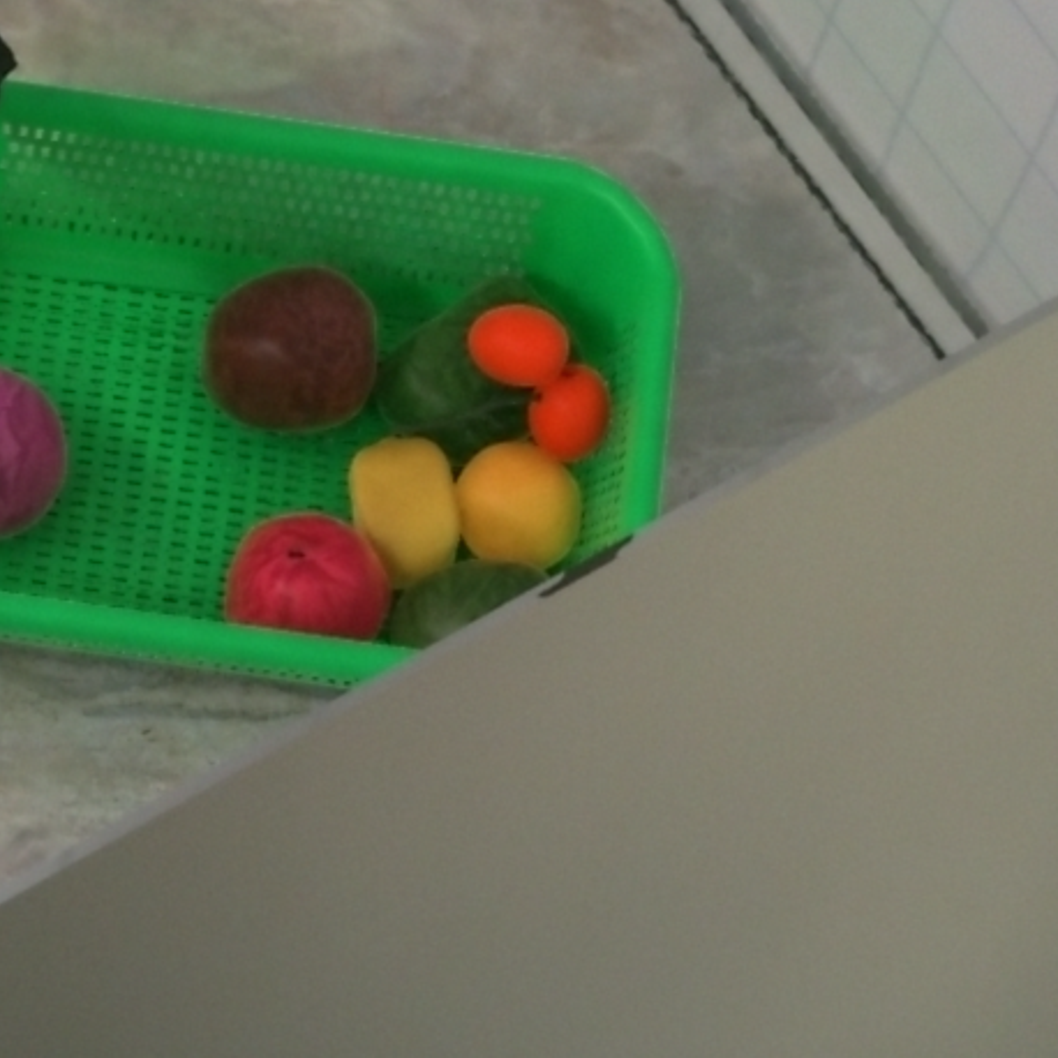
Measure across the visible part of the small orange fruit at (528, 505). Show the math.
Physical size ≈ 5.4 cm
Endpoints: (457, 505), (579, 505)
Apparent size = 579 - 457 = 122 px
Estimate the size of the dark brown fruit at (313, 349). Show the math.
Physical size ≈ 7.9 cm
Endpoints: (201, 349), (376, 349)
Apparent size = 376 - 201 = 175 px
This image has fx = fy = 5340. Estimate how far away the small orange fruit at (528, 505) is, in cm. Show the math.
Depth = focal length * physical size / apparent size = 5340 * 5.4 / 122 = 236.4 cm
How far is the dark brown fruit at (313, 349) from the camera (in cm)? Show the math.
Depth = focal length * physical size / apparent size = 5340 * 7.9 / 175 = 241.1 cm
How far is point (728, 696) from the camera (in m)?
1.55
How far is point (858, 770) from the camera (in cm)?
171.2
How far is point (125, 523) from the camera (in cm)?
240.8
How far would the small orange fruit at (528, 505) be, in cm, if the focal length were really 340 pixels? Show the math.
Depth = focal length * physical size / apparent size = 340 * 5.4 / 122 = 15.0 cm
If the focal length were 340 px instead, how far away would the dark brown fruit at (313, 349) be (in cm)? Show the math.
Depth = focal length * physical size / apparent size = 340 * 7.9 / 175 = 15.3 cm
